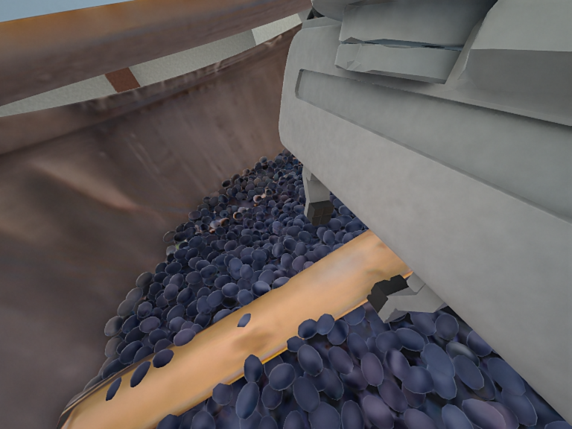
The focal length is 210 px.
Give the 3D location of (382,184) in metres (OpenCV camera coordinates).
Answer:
(0.038, -0.012, 0.081)

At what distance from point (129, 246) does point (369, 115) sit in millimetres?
235

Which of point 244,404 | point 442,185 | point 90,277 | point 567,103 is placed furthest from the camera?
point 90,277

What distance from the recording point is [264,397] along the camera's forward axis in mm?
105

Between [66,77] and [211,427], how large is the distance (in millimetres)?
232

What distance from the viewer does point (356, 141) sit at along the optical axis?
0.09 m

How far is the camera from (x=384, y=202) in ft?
0.27

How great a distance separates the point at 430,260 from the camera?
0.222 ft

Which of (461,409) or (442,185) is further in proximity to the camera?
(461,409)

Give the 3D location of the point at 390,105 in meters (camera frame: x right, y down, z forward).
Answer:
(0.038, -0.040, 0.076)

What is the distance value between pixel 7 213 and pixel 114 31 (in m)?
0.14

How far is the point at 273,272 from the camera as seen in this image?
0.539 ft

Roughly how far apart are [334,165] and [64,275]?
0.691 feet

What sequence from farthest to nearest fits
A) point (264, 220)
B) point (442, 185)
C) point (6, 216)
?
point (264, 220)
point (6, 216)
point (442, 185)

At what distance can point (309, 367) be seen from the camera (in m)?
0.10

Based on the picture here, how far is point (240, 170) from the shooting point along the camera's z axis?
343mm

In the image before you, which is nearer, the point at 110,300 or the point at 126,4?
the point at 126,4

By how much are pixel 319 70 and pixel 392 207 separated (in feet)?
0.27

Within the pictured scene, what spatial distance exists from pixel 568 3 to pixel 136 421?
20.0 cm

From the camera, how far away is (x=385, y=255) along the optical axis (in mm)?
131

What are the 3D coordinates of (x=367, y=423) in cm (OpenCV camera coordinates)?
(4.2, 10.7, 10.6)

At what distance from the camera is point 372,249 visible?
137 millimetres

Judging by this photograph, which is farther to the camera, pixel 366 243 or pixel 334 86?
pixel 366 243
